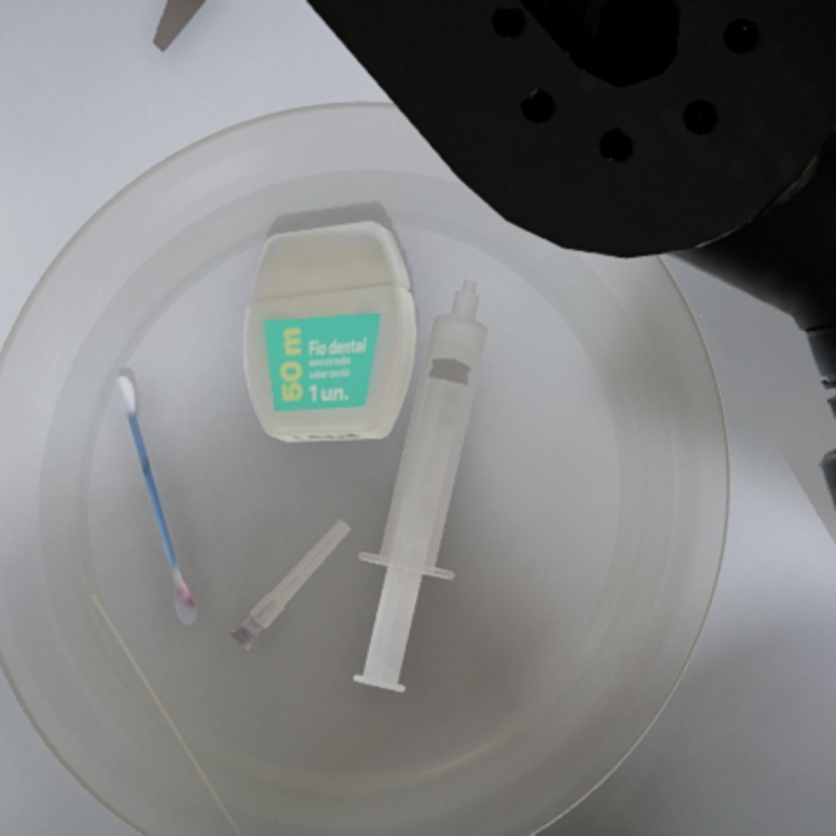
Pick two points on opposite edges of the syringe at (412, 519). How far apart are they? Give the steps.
Real size ≈ 11.2 cm
Edges: (389, 689), (441, 315)
Apparent size = sqrt((441 - 389)^2 + (689 - 315)^2) = 378 px
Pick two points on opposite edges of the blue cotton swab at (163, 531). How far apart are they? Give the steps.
Real size ≈ 8.0 cm
Edges: (120, 376), (189, 623)
Apparent size = sqrt((189 - 120)^2 + (623 - 376)^2) = 256 px
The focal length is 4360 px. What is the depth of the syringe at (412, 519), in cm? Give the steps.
Distance from the camera = focal length * real size / apparent size = 4360 * 11.2 / 378 = 129.2 cm
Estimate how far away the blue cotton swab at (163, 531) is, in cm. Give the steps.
Distance from the camera = focal length * real size / apparent size = 4360 * 8.0 / 256 = 136.2 cm
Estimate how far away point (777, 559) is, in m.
1.280
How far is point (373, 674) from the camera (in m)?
1.296
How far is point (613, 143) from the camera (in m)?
0.736
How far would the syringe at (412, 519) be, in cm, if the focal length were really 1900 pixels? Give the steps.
Distance from the camera = focal length * real size / apparent size = 1900 * 11.2 / 378 = 56.3 cm
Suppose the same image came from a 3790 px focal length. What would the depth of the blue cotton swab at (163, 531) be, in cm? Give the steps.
Distance from the camera = focal length * real size / apparent size = 3790 * 8.0 / 256 = 118.4 cm
